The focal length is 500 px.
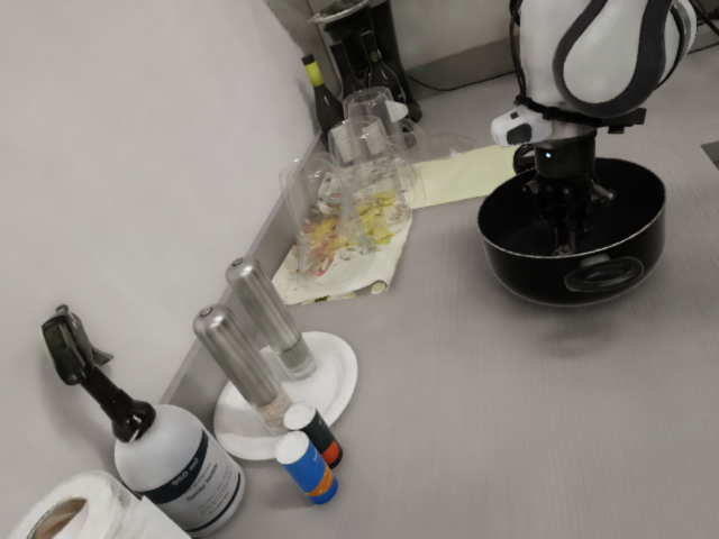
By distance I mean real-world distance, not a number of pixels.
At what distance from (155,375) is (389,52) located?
106.9 centimetres

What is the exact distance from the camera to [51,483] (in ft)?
1.733

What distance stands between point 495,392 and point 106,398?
443mm

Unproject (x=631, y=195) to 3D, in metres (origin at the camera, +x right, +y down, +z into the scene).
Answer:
(0.404, -0.109, 0.743)

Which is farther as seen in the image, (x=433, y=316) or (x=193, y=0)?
(x=193, y=0)

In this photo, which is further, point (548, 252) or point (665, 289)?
point (548, 252)

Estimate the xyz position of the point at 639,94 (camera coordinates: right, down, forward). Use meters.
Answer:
(0.262, -0.163, 0.468)

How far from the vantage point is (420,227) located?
0.977m

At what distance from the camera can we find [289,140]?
1.180m

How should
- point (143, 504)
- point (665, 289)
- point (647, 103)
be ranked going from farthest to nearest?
point (647, 103) → point (665, 289) → point (143, 504)

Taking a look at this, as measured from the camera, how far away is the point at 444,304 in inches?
30.65

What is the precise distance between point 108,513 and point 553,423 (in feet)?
1.469

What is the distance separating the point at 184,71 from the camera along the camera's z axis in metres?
0.855

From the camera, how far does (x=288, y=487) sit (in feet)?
2.030

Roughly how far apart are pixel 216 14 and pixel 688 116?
36.39 inches

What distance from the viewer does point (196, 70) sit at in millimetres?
885

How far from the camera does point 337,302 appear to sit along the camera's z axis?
882 mm
